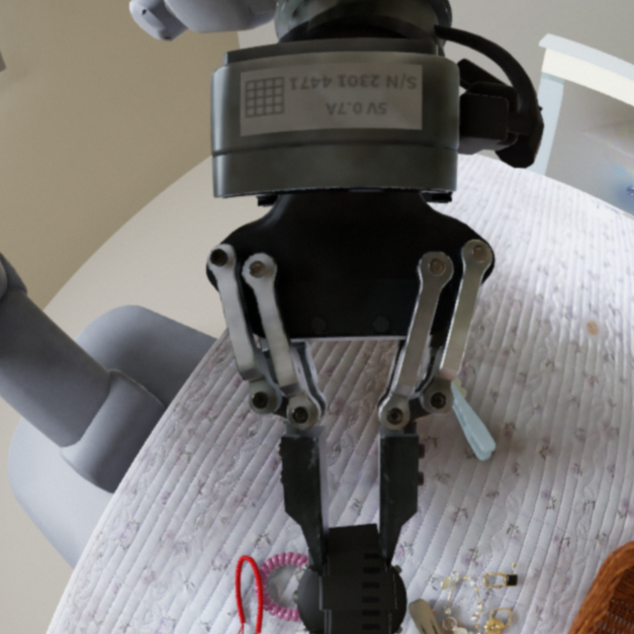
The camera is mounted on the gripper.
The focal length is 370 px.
The camera is separated from the purple coil hair tie at (293, 557) by 22.4 centimetres.
The estimated distance from the purple coil hair tie at (293, 557) to the metallic hair clip at (425, 623) is 10.4 centimetres.
The distance from the spot at pixel (341, 242) to the black wristwatch at (354, 593) is 11.1 centimetres.
Out of the black wristwatch at (354, 593) and the metallic hair clip at (425, 623), the one further from the camera is the metallic hair clip.
The distance separating the spot at pixel (431, 360) and the spot at pixel (448, 324) is roughly 2.3 centimetres.
Measured from the camera, the spot at pixel (18, 465) is 61.3 centimetres away.
Measured from the camera, the spot at pixel (453, 279) is 10.8 centimetres away.
